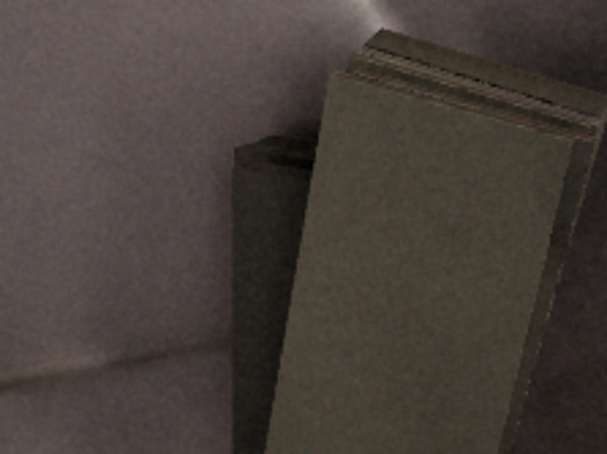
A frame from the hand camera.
Is the grey strip at (385, 409) less than 230mm out from the lens?
A) No
B) Yes
-> A
Distance of point (93, 433) from the lens?
A) 218mm
B) 1268mm
C) 392mm
D) 705mm
-> C
Can you tell me whether point (494, 254) or point (592, 409) is closer to the camera?
A) point (592, 409)
B) point (494, 254)
-> B
Work out how far point (420, 23) is from the camera's viewpoint.
A) 119mm
B) 234mm
C) 167mm
D) 329mm
-> D
